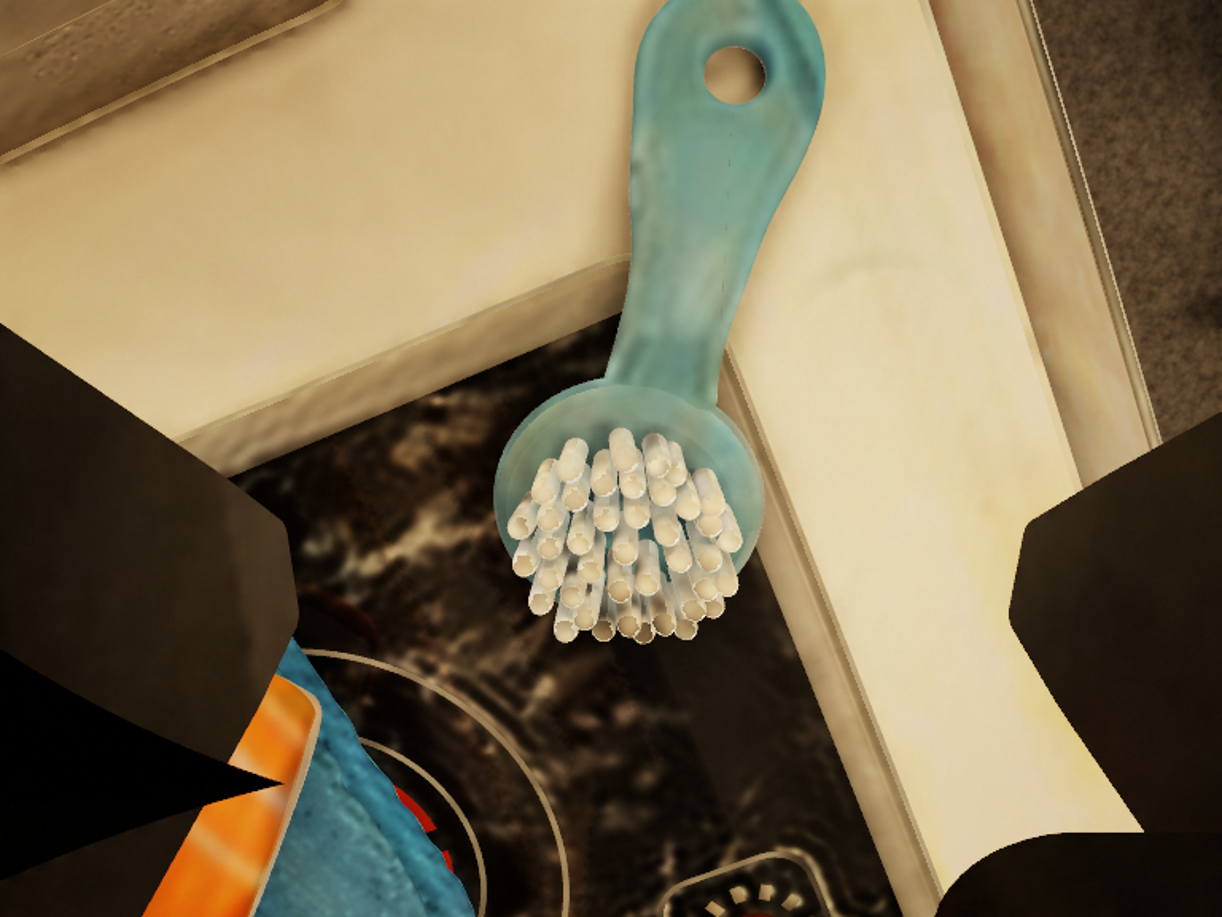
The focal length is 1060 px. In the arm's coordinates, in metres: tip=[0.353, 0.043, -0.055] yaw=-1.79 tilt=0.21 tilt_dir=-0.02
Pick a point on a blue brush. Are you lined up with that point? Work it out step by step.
Blue brush: pixel (683, 492)
Going straight down, the gripper lands at: (654, 468)
Error right in the image ≈ 0.004 m
Error up in the image ≈ -0.004 m
Image right, in the arm's axes = (cos(yaw), sin(yaw)) = (cos(-1.79), sin(-1.79)) = (-0.217, -0.976)
Image up, in the arm's axes = (-sin(yaw), cos(yaw)) = (0.976, -0.217)
Move = error right × image right + error up × image up = 0.004 × (-0.217, -0.976) + (-0.004) × (0.976, -0.217) = (-0.005, -0.003) m
Target = tip + move = (0.353, 0.043) + (-0.005, -0.003) = (0.348, 0.040) m
Length of the move = √((-0.005)² + (-0.003)²) = 0.006 m
Lined up (within 0.02 m)? 0.006 < 0.02, so yes
